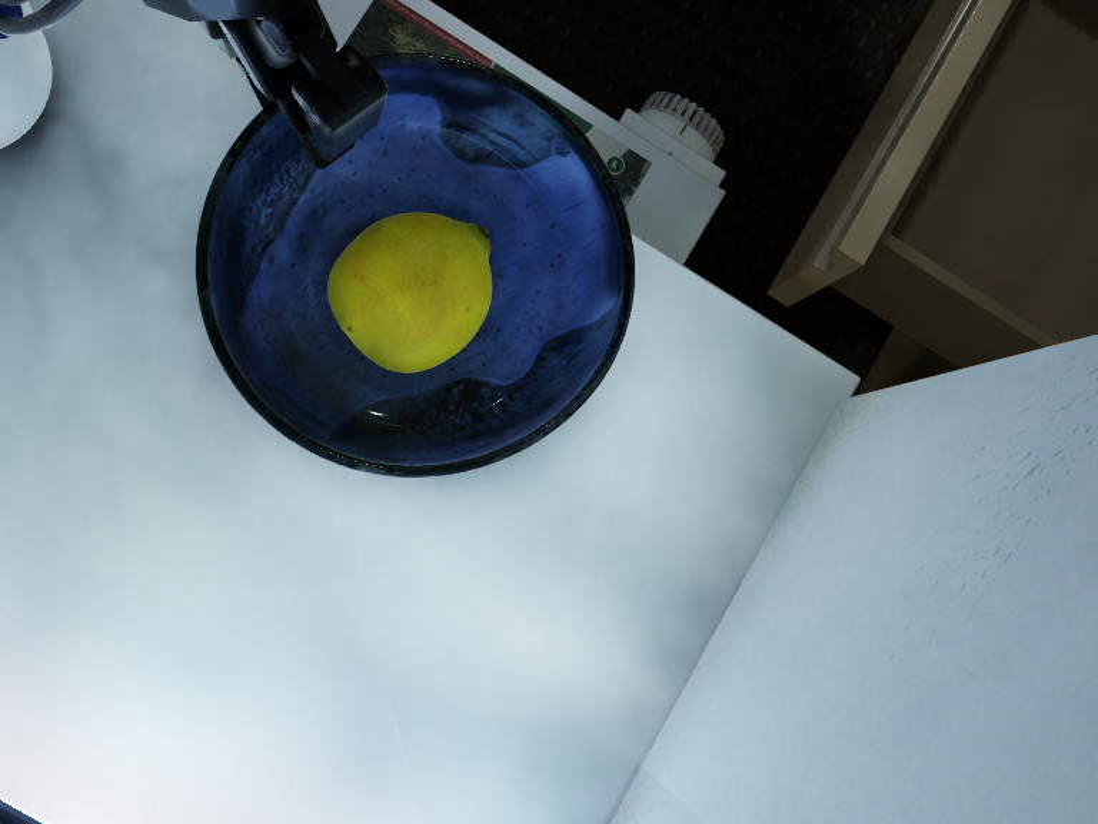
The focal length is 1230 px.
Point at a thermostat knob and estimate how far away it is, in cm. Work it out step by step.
Location: (674, 108)
Endpoints: (649, 96), (723, 143)
Span in the image = √((723 - 649)² + (143 - 96)²) = 88 px
Real span ≈ 5.9 cm
Depth = focal length · real span / span in the image = 1230 · 5.9 / 88 = 82.5 cm
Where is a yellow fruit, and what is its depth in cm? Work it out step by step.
Location: (396, 286)
Endpoints: (327, 292), (491, 292)
Span in the image = 491 - 327 = 164 px
Real span ≈ 7.0 cm
Depth = focal length · real span / span in the image = 1230 · 7.0 / 164 = 52.5 cm
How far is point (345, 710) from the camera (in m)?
0.569
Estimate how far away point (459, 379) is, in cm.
57.4
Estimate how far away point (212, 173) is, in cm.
58.1
